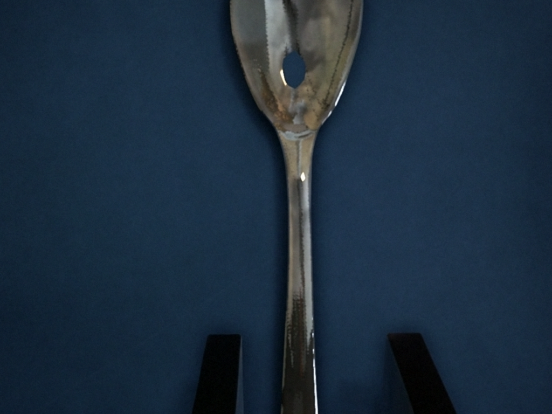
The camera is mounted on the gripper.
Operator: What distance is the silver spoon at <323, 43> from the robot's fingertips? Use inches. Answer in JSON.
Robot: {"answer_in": 3.2}
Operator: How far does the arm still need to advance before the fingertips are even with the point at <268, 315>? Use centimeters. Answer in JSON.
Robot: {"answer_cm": 1.7}
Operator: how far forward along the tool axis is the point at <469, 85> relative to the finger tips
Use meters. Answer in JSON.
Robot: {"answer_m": 0.048}
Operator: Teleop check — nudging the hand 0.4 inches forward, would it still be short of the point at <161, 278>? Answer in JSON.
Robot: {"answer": true}
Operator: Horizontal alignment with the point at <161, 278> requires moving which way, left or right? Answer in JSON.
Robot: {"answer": "left"}
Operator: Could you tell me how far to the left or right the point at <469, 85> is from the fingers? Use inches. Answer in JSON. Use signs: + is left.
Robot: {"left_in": -1.7}
